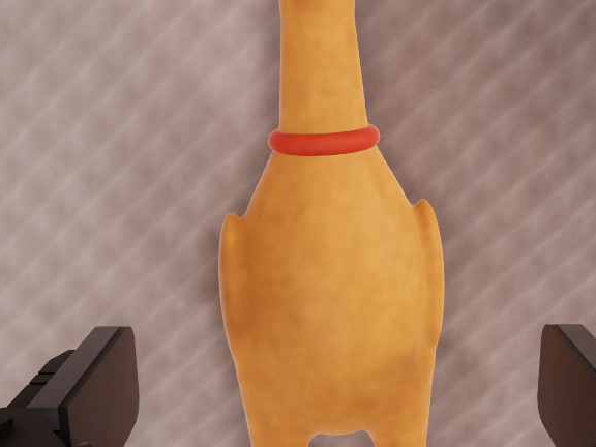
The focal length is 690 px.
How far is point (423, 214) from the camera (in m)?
0.151
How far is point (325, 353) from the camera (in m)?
0.142
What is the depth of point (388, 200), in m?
0.143
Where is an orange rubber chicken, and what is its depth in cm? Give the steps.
Location: (311, 290)
Edge pixels: (223, 223), (437, 223)
Size in the image = 437 - 223 = 214 px
True size: about 4.6 cm
Depth = focal length * true size / size in the image = 690 * 4.6 / 214 = 14.8 cm
